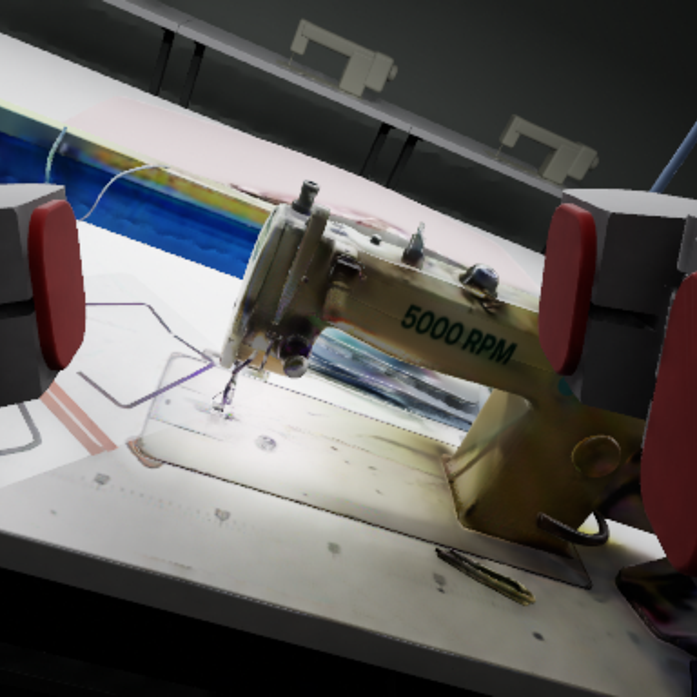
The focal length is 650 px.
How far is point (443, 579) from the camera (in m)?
0.578
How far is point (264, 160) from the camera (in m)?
1.435
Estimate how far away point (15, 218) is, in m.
0.106
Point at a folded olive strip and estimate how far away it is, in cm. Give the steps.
Position in the image: (521, 592)
Opposite edges: (435, 551), (535, 601)
Size in the image = sqrt((535 - 435)**2 + (601 - 551)**2) = 112 px
Actual size ~ 10.0 cm
Depth = focal length * actual size / size in the image = 650 * 10.0 / 112 = 58.0 cm
